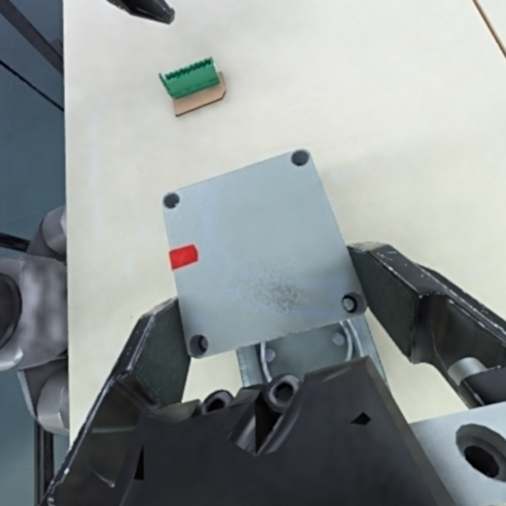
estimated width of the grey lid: 7 cm
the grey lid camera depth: 10 cm
